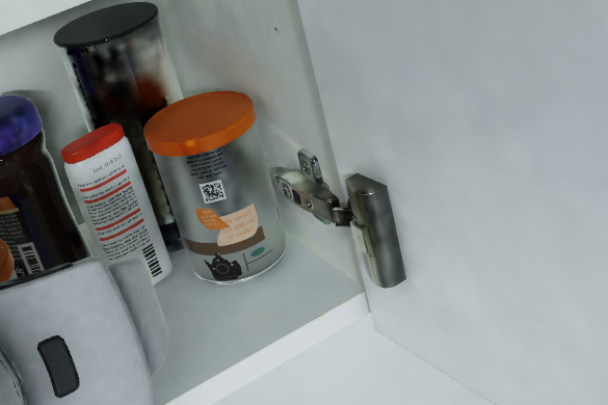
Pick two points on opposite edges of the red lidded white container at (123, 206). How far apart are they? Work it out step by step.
Physical size: about 4.8 cm
Endpoints: (84, 221), (148, 198)
Apparent size = sqrt((148 - 84)^2 + (221 - 198)^2) = 68 px
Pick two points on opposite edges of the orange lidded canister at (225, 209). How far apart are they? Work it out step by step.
Physical size: about 7.1 cm
Endpoints: (176, 224), (275, 194)
Apparent size = sqrt((275 - 176)^2 + (224 - 194)^2) = 103 px
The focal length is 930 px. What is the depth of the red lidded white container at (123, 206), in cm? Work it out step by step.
Depth = focal length * physical size / apparent size = 930 * 4.8 / 68 = 65.6 cm
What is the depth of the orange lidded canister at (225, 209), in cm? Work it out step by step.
Depth = focal length * physical size / apparent size = 930 * 7.1 / 103 = 64.1 cm
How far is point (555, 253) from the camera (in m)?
0.424
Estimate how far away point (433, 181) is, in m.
0.479
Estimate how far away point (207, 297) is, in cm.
63.9
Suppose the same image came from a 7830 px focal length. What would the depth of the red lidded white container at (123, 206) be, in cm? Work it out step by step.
Depth = focal length * physical size / apparent size = 7830 * 4.8 / 68 = 552.7 cm
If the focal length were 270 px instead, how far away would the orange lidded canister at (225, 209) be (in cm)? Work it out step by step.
Depth = focal length * physical size / apparent size = 270 * 7.1 / 103 = 18.6 cm
